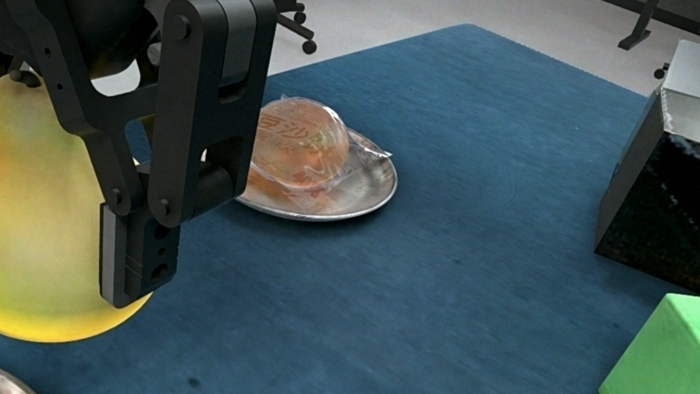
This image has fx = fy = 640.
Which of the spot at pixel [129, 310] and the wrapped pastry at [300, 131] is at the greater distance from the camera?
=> The wrapped pastry at [300, 131]
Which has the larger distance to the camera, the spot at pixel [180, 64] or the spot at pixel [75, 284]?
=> The spot at pixel [75, 284]
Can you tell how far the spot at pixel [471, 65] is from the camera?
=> 28.5 inches
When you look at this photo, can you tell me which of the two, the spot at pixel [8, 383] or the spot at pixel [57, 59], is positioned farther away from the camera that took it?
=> The spot at pixel [8, 383]
